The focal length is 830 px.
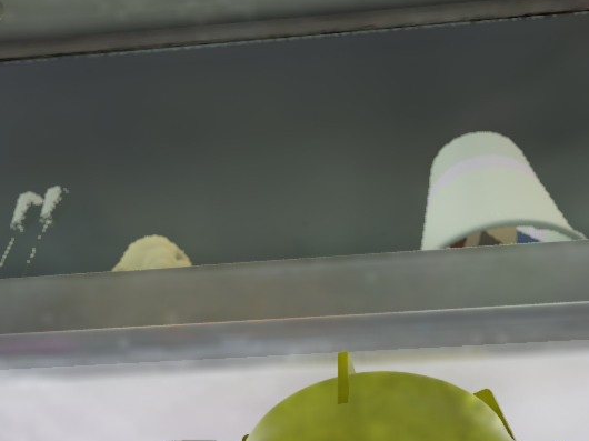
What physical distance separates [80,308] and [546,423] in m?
0.137

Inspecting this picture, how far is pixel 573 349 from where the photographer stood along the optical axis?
159 millimetres

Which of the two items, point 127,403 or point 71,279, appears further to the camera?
point 71,279

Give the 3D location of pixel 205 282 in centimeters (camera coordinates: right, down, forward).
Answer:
(-2.6, 1.8, 24.5)

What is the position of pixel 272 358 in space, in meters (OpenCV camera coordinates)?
(-0.004, 0.028, 0.166)

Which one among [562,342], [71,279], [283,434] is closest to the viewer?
[283,434]

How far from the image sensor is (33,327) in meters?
0.238

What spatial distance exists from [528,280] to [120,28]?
0.283 m

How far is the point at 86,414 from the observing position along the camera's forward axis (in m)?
0.178

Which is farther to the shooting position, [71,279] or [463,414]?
[71,279]

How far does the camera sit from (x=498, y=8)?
0.403 meters

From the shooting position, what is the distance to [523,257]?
236 mm

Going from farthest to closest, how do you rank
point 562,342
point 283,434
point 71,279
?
point 71,279, point 562,342, point 283,434

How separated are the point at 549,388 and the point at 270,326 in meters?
0.059

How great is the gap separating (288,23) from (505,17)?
0.106 metres

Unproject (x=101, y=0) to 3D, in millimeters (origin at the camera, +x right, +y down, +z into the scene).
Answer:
(-97, -111, 425)

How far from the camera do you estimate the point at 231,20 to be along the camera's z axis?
1.405 ft

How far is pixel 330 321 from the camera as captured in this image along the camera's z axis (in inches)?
6.68

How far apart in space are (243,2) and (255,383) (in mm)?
291

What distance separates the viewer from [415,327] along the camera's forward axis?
0.165 metres

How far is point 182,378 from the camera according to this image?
169 mm

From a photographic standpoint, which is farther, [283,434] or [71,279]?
[71,279]
